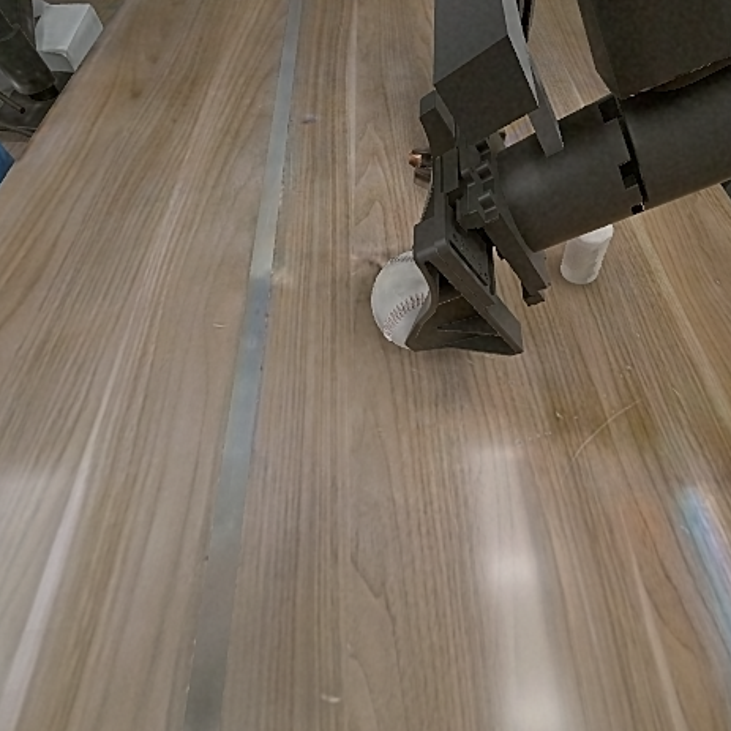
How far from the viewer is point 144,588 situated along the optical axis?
0.264m

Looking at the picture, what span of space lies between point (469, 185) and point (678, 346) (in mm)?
253

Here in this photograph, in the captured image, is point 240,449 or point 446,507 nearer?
point 446,507

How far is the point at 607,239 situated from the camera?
11.51 inches

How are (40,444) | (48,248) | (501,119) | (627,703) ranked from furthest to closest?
(48,248), (40,444), (627,703), (501,119)

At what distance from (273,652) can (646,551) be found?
22.6 cm

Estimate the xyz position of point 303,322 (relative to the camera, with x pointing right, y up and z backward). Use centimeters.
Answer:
(-4.6, 3.7, -33.9)

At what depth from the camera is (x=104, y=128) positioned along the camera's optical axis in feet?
1.551

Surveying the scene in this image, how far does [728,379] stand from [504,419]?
182 mm

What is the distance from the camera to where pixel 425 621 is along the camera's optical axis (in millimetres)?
242

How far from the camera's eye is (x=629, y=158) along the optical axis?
6.07 inches

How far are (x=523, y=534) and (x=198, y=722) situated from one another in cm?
19.8

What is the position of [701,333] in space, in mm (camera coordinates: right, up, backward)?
(279, 27, -306)

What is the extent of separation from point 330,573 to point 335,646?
1.38 inches

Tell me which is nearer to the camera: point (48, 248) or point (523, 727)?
point (523, 727)

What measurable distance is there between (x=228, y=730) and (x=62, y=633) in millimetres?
106

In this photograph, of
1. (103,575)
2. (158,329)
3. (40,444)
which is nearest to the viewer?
(103,575)

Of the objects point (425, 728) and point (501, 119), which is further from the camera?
point (425, 728)

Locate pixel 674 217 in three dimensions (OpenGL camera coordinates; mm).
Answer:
(310, 149, -365)

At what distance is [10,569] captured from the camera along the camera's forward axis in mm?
276

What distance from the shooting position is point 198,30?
570 mm

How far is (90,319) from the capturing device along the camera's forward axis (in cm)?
35.4

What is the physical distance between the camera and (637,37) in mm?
116
